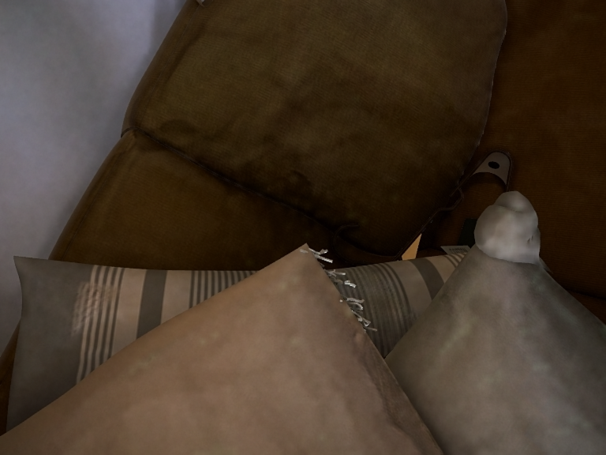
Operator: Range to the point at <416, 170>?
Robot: ~89.3cm
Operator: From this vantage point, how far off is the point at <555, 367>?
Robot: ~50.6cm
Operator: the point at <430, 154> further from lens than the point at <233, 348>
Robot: Yep
